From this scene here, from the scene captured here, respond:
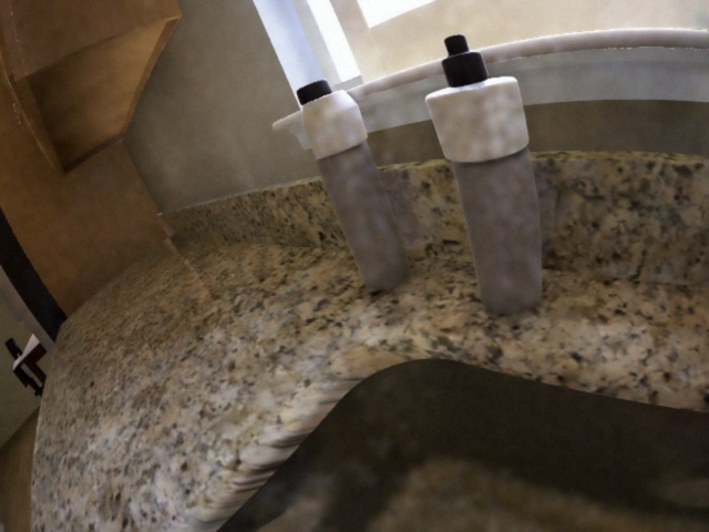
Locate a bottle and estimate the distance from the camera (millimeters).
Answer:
[362, 183], 286 millimeters

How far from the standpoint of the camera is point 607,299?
20.8 centimetres

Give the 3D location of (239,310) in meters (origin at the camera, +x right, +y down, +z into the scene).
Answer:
(-0.159, 0.062, 0.425)

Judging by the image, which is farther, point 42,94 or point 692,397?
point 42,94

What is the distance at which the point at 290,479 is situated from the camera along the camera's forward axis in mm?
235

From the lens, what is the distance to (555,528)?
0.23 meters

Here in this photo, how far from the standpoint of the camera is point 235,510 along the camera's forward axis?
197 mm

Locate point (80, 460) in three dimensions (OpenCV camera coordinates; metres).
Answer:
(-0.350, 0.248, 0.250)

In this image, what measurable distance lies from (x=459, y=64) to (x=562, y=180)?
12.4cm

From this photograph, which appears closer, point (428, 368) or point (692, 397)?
point (692, 397)

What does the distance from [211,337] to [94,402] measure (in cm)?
24.4

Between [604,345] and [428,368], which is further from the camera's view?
[428,368]

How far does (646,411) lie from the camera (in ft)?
0.48

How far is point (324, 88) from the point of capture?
0.26 m

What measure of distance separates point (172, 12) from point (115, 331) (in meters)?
0.64

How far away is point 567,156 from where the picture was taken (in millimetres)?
203

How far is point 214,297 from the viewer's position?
497 mm

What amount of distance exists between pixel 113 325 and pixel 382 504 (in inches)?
26.64
